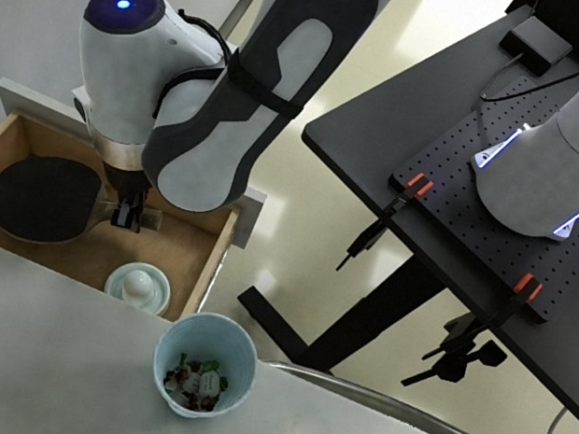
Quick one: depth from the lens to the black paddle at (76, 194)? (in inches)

roughly 26.5 inches

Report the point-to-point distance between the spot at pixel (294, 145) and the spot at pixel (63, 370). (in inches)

roughly 62.7 inches

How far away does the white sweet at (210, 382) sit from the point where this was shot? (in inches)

roughly 17.9 inches

